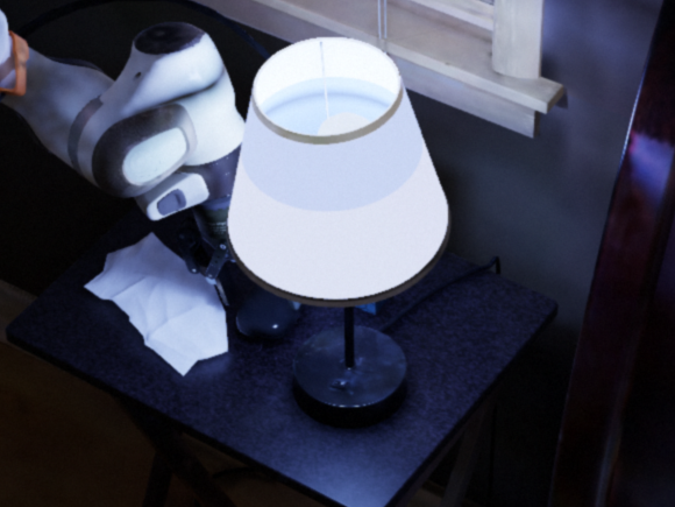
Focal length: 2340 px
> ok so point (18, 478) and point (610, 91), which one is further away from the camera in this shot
Point (18, 478).
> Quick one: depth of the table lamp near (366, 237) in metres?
About 2.17 metres.
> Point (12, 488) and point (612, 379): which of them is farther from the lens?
Point (12, 488).
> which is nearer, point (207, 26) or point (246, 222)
Point (246, 222).
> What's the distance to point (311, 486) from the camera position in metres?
About 2.35 metres.
